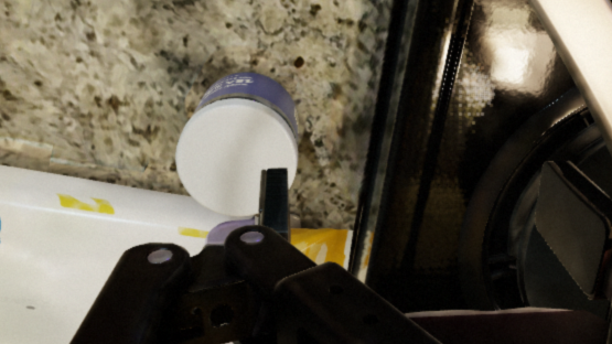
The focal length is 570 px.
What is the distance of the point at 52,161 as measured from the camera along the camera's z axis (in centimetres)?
39.6

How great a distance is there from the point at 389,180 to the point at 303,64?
0.096 m

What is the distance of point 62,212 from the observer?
13.93 inches

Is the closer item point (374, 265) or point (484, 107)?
point (484, 107)

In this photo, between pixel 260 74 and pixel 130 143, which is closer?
pixel 260 74

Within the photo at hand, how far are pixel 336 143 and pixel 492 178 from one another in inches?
4.18

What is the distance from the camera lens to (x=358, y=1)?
1.168ft

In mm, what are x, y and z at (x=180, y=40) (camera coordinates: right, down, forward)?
(-80, -84, 365)

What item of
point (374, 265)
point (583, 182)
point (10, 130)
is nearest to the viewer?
point (583, 182)

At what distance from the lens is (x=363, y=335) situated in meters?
0.084

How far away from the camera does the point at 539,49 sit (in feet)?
1.024

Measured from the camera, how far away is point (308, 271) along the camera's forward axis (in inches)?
3.92

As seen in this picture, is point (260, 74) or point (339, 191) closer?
point (260, 74)

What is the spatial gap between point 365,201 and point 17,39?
0.848 feet

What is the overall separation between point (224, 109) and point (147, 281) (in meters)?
0.199

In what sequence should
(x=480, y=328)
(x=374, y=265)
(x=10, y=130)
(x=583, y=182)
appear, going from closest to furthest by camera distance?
(x=480, y=328)
(x=583, y=182)
(x=374, y=265)
(x=10, y=130)

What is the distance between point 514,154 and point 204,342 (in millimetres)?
260

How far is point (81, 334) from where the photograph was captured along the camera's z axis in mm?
92

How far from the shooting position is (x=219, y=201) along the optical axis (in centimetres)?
31.7

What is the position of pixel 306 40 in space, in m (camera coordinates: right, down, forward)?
(0.000, -0.084, 0.365)

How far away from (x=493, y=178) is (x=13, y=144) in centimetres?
31.5

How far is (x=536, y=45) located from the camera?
1.021 feet

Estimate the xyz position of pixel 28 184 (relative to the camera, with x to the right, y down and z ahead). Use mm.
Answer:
(-177, 8, 364)
